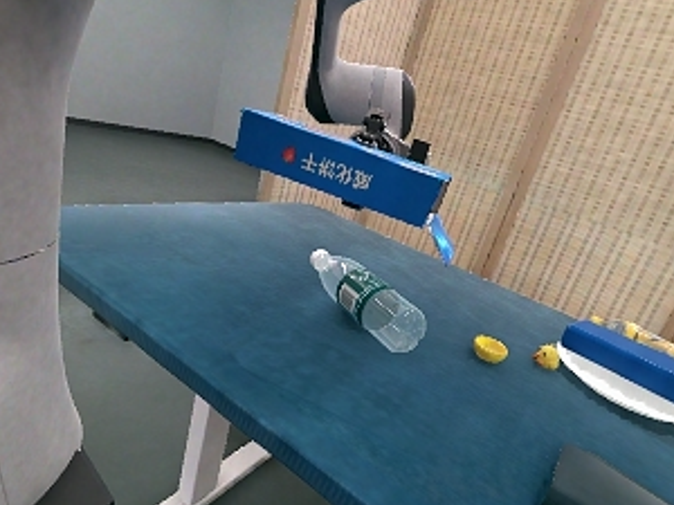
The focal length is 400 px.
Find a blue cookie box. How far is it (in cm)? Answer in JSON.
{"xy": [297, 162], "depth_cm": 39.3}
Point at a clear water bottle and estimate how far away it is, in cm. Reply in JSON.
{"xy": [338, 277], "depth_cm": 55.6}
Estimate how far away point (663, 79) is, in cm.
94.6
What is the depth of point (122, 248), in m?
0.556
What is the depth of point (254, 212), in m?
0.906
